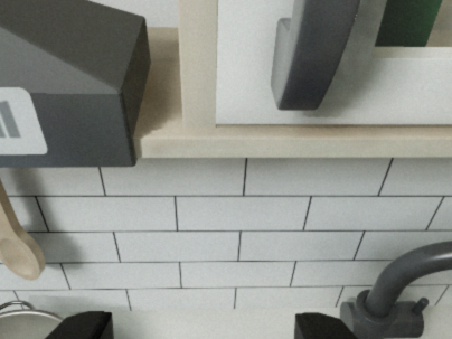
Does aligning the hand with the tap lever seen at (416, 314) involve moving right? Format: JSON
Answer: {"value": true}
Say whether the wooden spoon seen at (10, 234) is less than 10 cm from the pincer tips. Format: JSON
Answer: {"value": false}
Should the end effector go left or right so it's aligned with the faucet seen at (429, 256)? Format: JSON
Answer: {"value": "right"}
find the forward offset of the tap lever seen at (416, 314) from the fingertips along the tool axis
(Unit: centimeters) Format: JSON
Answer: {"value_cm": 19.0}
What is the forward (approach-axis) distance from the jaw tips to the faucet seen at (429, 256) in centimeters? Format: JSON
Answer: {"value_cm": 15.0}
